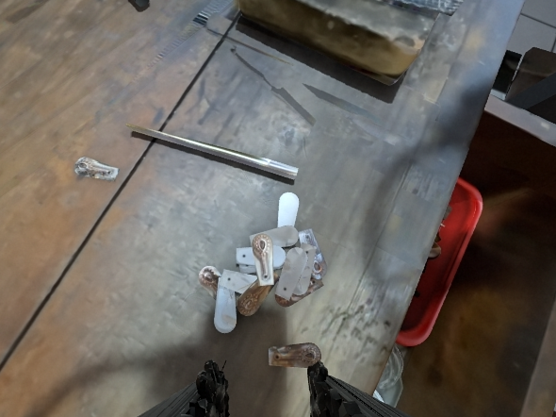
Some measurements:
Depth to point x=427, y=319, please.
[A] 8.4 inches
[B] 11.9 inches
B
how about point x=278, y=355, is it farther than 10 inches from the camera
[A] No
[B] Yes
A
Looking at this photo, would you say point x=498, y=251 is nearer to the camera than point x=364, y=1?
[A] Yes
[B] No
B
